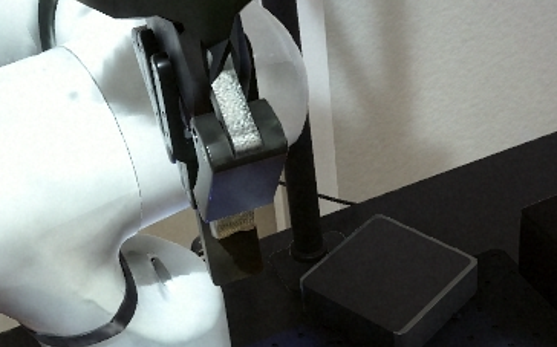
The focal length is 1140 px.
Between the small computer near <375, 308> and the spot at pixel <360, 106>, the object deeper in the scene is the spot at pixel <360, 106>.
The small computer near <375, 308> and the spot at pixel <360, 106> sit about 829 mm from each other.
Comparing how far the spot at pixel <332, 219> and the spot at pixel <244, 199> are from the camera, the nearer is the spot at pixel <244, 199>.
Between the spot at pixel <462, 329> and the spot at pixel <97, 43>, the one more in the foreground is the spot at pixel <97, 43>.
